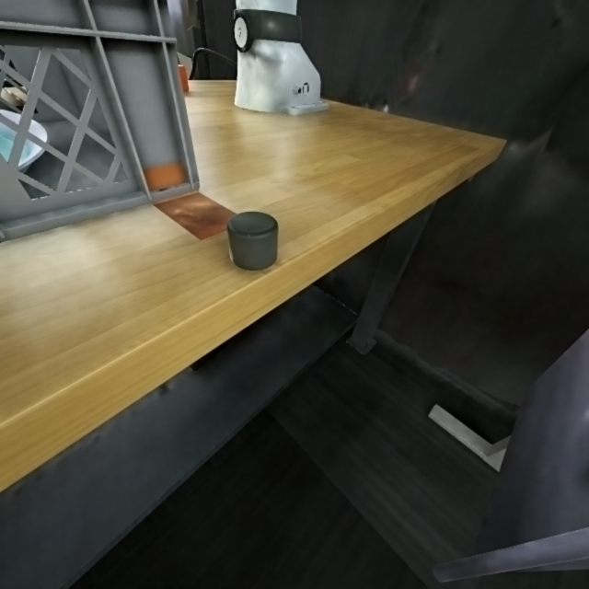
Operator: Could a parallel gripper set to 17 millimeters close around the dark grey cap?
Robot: no
